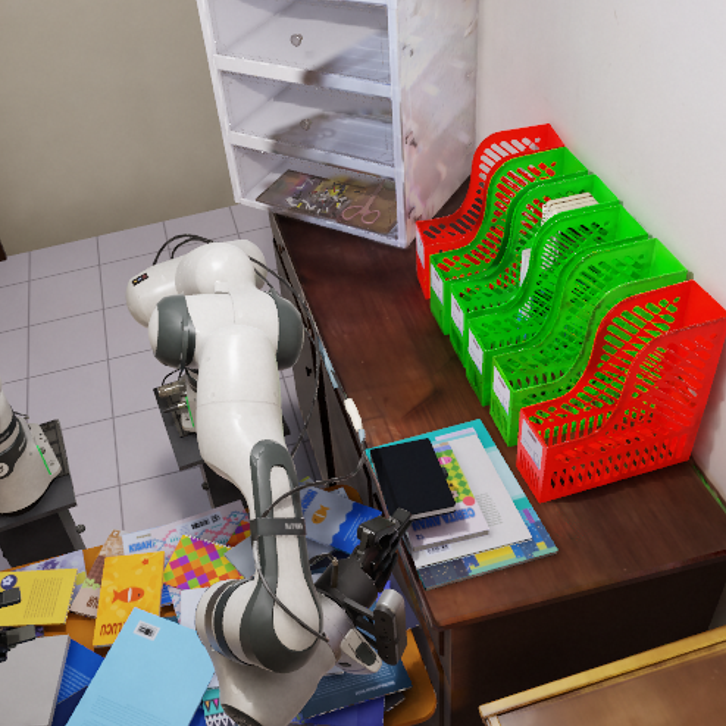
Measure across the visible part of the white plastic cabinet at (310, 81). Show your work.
Physical span ≈ 55.0 cm
Edges: (211, 79), (475, 85)
Span in the image = √((475 - 211)² + (85 - 79)²) = 264 px
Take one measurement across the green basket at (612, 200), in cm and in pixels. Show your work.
Physical span ≈ 34.5 cm
Edges: (449, 328), (595, 174)
Span in the image = √((595 - 449)² + (328 - 174)²) = 212 px
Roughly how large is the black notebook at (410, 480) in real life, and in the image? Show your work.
Physical span ≈ 10.2 cm
Edges: (380, 488), (448, 471)
Span in the image = √((448 - 380)² + (488 - 471)²) = 70 px
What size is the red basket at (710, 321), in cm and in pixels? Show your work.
Physical span ≈ 37.1 cm
Edges: (543, 502), (721, 305)
Span in the image = √((721 - 543)² + (502 - 305)²) = 266 px
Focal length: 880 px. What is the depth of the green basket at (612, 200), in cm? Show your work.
Distance = focal length · physical span / span in the image = 880 · 34.5 / 212 = 143.2 cm
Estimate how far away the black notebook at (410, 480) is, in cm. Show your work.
Distance = focal length · physical span / span in the image = 880 · 10.2 / 70 = 128.2 cm
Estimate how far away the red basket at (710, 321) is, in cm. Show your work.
Distance = focal length · physical span / span in the image = 880 · 37.1 / 266 = 122.7 cm
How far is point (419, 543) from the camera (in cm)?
126.0
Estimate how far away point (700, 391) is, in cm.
122.6
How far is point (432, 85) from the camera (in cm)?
169.3
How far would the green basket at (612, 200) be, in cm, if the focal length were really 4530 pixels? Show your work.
Distance = focal length · physical span / span in the image = 4530 · 34.5 / 212 = 737.2 cm
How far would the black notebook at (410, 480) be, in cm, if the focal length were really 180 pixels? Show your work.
Distance = focal length · physical span / span in the image = 180 · 10.2 / 70 = 26.2 cm
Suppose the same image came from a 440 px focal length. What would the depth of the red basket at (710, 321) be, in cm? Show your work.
Distance = focal length · physical span / span in the image = 440 · 37.1 / 266 = 61.4 cm
